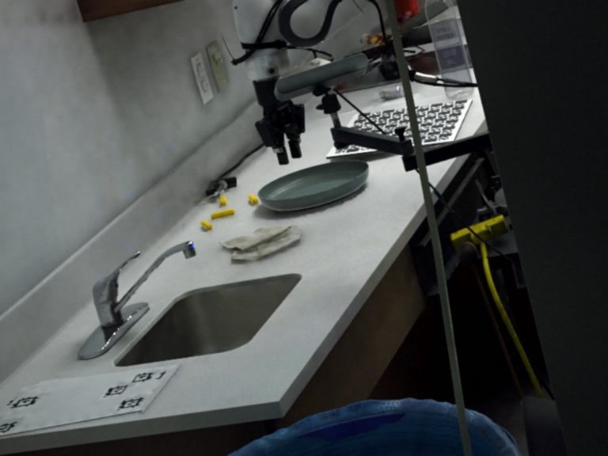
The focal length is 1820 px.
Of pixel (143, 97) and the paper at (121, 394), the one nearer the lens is the paper at (121, 394).
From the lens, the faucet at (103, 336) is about 3.32 m away.
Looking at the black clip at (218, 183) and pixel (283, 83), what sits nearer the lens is pixel (283, 83).
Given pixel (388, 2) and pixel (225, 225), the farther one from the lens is pixel (225, 225).
